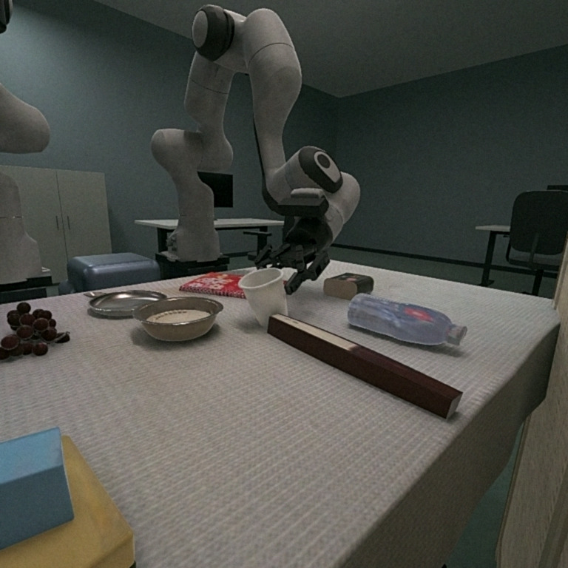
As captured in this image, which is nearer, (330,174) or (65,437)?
(65,437)

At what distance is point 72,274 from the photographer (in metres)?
0.933

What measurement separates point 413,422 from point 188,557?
8.94 inches

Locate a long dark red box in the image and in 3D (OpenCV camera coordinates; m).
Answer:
(381, 373), at (0.111, 0.102, 0.379)

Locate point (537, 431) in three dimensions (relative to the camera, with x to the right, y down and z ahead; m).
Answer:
(0.513, 0.299, 0.671)

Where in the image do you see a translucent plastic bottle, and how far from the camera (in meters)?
[393,325], 0.512 meters

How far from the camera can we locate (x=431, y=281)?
37.20 inches

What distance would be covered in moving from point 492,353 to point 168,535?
18.76 inches

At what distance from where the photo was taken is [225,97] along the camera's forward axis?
909 mm

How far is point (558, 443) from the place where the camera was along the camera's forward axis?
0.489 m

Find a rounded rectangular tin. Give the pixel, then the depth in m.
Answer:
[336, 285], 0.746 m

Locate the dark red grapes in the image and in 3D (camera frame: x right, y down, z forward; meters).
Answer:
[36,323], at (-0.335, 0.054, 0.448)

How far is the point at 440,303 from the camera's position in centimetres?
73.2

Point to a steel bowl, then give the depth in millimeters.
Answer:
[186, 328], 479 millimeters

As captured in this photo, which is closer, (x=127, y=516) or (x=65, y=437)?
(x=127, y=516)

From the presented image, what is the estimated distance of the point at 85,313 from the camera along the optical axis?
604 mm

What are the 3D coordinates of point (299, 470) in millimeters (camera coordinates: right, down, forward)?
(13, 149, 266)

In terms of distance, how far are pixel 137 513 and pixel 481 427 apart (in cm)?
34.9

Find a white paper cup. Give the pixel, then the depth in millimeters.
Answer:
(259, 296), 531 millimeters

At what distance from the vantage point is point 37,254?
2.584 ft

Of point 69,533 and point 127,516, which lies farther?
point 127,516

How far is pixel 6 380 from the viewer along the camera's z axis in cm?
38.0

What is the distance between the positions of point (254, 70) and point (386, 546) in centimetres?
79.4
